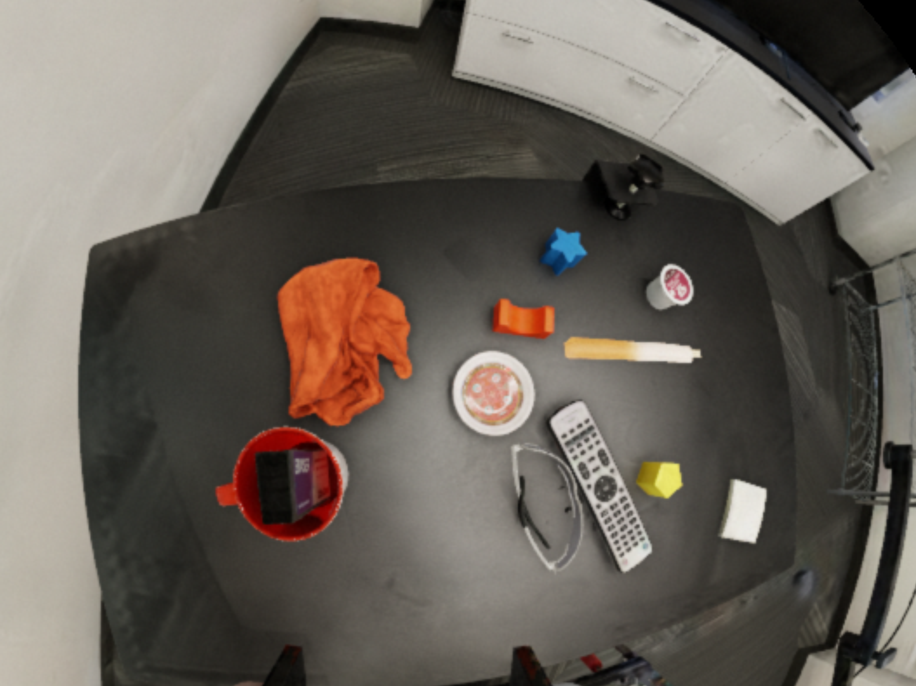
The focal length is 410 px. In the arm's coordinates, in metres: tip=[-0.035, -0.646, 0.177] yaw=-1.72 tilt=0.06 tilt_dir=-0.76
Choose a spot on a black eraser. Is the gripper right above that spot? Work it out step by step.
Black eraser: pixel (289, 471)
Where the gripper would land: (400, 531)
Offset right in the picture ≈ -0.081 m
Offset up in the picture ≈ 0.073 m
Picture right, in the arm's axes = (cos(yaw), sin(yaw)) = (cos(-1.72), sin(-1.72)) = (-0.149, -0.989)
Picture up, in the arm's axes = (-sin(yaw), cos(yaw)) = (0.989, -0.149)
Move = offset right * picture right + offset up * picture up = -0.081 * (-0.149, -0.989) + 0.073 * (0.989, -0.149) = (0.084, 0.069) m
Target = tip + move = (-0.035, -0.646) + (0.084, 0.069) = (0.049, -0.577) m
Distance to move = sqrt(0.084^2 + 0.069^2) = 0.109 m
Lined up (within 0.02 m)? 0.109 >= 0.02, so no
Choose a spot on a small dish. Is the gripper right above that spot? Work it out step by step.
Small dish: pixel (504, 386)
Where the gripper would land: (400, 531)
Offset right in the picture ≈ 0.110 m
Offset up in the picture ≈ 0.151 m
Picture right, in the arm's axes = (cos(yaw), sin(yaw)) = (cos(-1.72), sin(-1.72)) = (-0.149, -0.989)
Picture up, in the arm's axes = (-sin(yaw), cos(yaw)) = (0.989, -0.149)
Move = offset right * picture right + offset up * picture up = 0.110 * (-0.149, -0.989) + 0.151 * (0.989, -0.149) = (0.133, -0.131) m
Target = tip + move = (-0.035, -0.646) + (0.133, -0.131) = (0.098, -0.777) m
Distance to move = sqrt(0.133^2 + (-0.131)^2) = 0.187 m
Lined up (within 0.02 m)? 0.187 >= 0.02, so no
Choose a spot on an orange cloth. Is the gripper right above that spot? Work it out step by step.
Orange cloth: pixel (367, 320)
Where the gripper would land: (400, 531)
Offset right in the picture ≈ -0.034 m
Offset up in the picture ≈ 0.219 m
Picture right, in the arm's axes = (cos(yaw), sin(yaw)) = (cos(-1.72), sin(-1.72)) = (-0.149, -0.989)
Picture up, in the arm's axes = (-sin(yaw), cos(yaw)) = (0.989, -0.149)
Move = offset right * picture right + offset up * picture up = -0.034 * (-0.149, -0.989) + 0.219 * (0.989, -0.149) = (0.222, 0.001) m
Target = tip + move = (-0.035, -0.646) + (0.222, 0.001) = (0.187, -0.645) m
Distance to move = sqrt(0.222^2 + 0.001^2) = 0.222 m
Lined up (within 0.02 m)? 0.222 >= 0.02, so no
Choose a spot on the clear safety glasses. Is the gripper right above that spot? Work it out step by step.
Clear safety glasses: pixel (564, 561)
Where the gripper would land: (400, 531)
Offset right in the picture ≈ 0.176 m
Offset up in the picture ≈ -0.039 m
Picture right, in the arm's axes = (cos(yaw), sin(yaw)) = (cos(-1.72), sin(-1.72)) = (-0.149, -0.989)
Picture up, in the arm's axes = (-sin(yaw), cos(yaw)) = (0.989, -0.149)
Move = offset right * picture right + offset up * picture up = 0.176 * (-0.149, -0.989) + (-0.039) * (0.989, -0.149) = (-0.065, -0.168) m
Target = tip + move = (-0.035, -0.646) + (-0.065, -0.168) = (-0.100, -0.814) m
Distance to move = sqrt((-0.065)^2 + (-0.168)^2) = 0.180 m
Lined up (within 0.02 m)? 0.180 >= 0.02, so no
